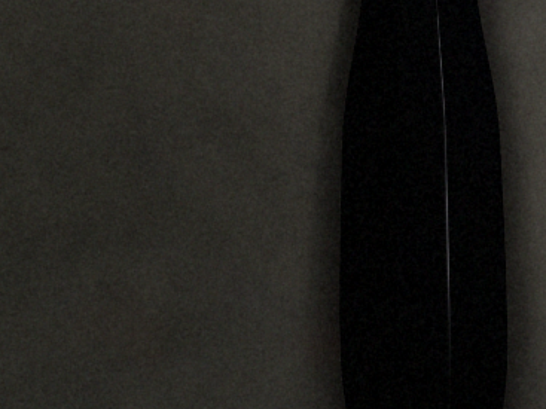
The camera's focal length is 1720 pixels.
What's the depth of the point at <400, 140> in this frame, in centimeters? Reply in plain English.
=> Around 25.9 centimeters.
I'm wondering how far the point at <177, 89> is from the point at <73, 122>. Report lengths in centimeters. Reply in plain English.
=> ~1.8 centimeters
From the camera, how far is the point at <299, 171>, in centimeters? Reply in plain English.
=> The camera is 27.5 centimeters from the point at <299, 171>.
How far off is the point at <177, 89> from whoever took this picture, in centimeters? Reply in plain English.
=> I'd say 27.4 centimeters.
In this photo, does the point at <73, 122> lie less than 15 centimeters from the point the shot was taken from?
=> Nope
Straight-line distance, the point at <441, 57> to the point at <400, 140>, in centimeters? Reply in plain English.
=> Best guess: 1.4 centimeters.
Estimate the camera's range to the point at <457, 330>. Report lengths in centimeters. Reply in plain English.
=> 26.1 centimeters.
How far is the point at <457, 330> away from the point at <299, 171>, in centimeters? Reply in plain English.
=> Approximately 3.7 centimeters.
